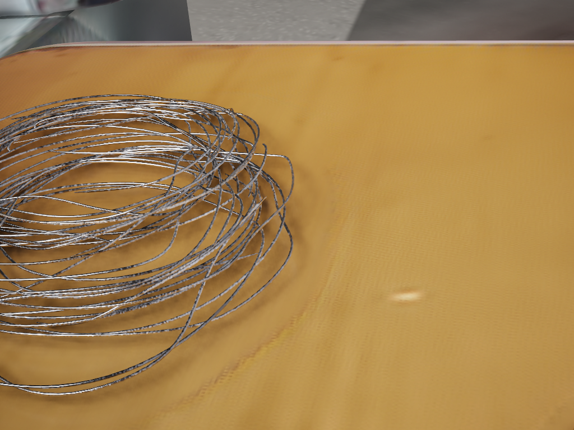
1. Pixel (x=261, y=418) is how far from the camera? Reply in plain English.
Its depth is about 17.6 cm.
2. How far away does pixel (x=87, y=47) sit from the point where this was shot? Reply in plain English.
The camera is 36.6 cm from pixel (x=87, y=47).
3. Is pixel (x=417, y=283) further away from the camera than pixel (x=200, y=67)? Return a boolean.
false
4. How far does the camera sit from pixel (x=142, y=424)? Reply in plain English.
Estimated at 17.8 cm.
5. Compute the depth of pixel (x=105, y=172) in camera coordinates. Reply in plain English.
Depth: 27.1 cm.
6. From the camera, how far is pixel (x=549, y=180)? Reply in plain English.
24.6 cm from the camera.
